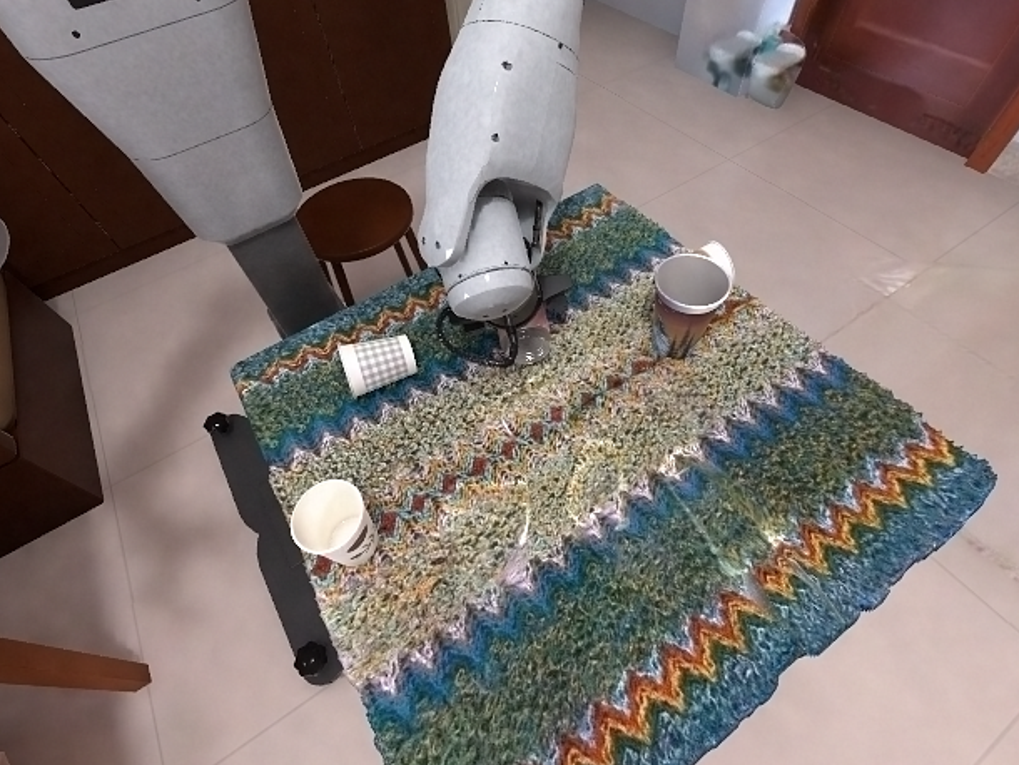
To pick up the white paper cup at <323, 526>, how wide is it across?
95mm.

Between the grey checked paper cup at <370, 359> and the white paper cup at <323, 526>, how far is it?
207mm.

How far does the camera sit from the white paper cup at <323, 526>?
560mm.

